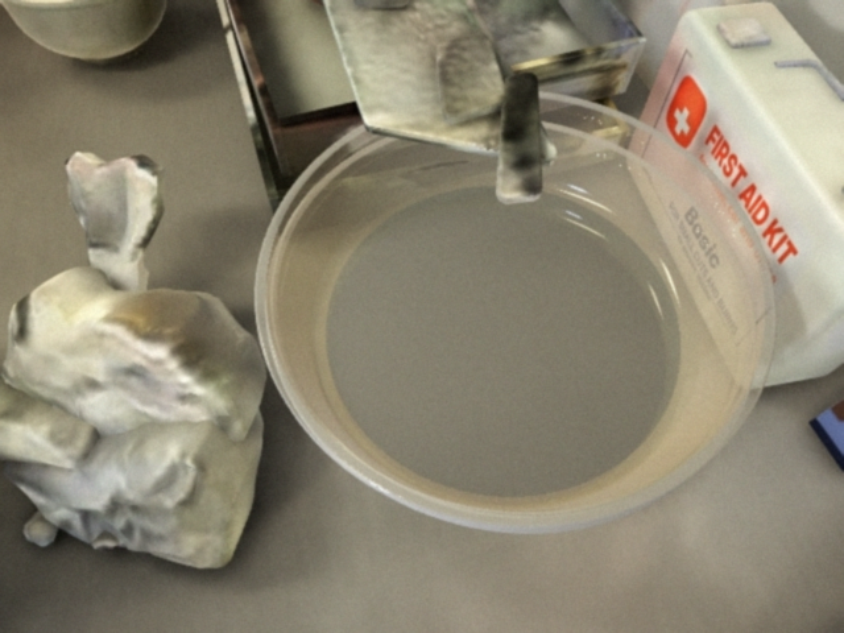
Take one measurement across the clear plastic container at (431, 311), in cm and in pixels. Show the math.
Actual span ≈ 25.7 cm
Edges: (267, 365), (769, 270)
Span in the image = √((769 − 267)² + (365 − 270)²) = 511 px
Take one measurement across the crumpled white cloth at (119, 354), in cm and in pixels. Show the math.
Actual span ≈ 13.1 cm
Edges: (8, 338), (266, 375)
Span in the image = √((266 − 8)² + (375 − 338)²) = 261 px
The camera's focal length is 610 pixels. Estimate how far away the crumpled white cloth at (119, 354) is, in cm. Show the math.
Distance = focal length × actual span ÷ span in the image = 610 × 13.1 ÷ 261 = 30.6 cm
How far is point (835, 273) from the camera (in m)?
0.277
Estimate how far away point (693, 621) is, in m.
0.299
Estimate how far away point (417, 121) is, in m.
0.351
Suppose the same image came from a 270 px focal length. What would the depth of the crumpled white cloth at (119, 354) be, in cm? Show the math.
Distance = focal length × actual span ÷ span in the image = 270 × 13.1 ÷ 261 = 13.6 cm
